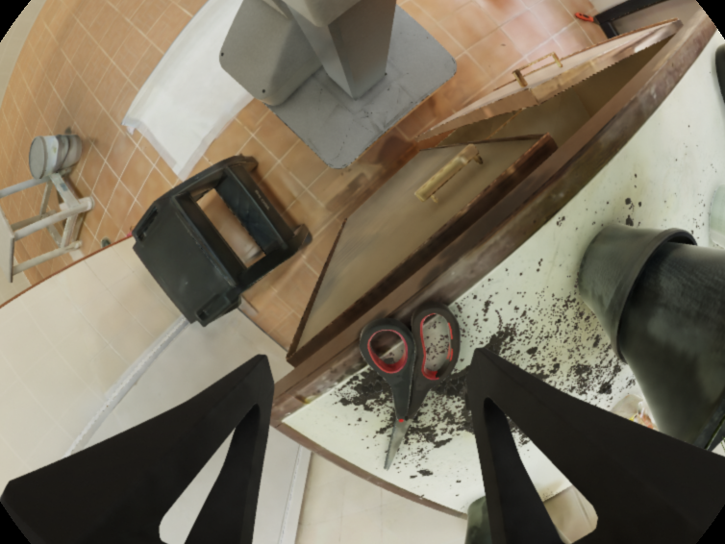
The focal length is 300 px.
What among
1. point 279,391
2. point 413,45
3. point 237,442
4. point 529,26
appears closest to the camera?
point 237,442

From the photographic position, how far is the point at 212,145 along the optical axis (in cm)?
101.1

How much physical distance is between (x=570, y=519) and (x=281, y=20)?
1.135 metres

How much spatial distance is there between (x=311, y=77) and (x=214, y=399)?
0.883m

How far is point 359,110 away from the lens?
74.7 centimetres

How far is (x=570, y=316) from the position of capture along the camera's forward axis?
211 mm

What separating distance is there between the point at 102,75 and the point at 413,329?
1.822 meters

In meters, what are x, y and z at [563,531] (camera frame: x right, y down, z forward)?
(0.346, 0.448, 0.281)

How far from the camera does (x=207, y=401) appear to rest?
0.050m

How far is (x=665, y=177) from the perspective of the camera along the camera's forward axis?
157 mm

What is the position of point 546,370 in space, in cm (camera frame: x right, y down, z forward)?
(17.5, 9.4, 23.3)

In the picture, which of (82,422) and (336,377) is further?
(82,422)

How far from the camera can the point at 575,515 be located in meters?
0.290

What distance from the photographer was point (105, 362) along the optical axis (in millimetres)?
600

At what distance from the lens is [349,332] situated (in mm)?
244

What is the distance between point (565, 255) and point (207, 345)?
3.689 feet

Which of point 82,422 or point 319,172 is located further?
point 319,172
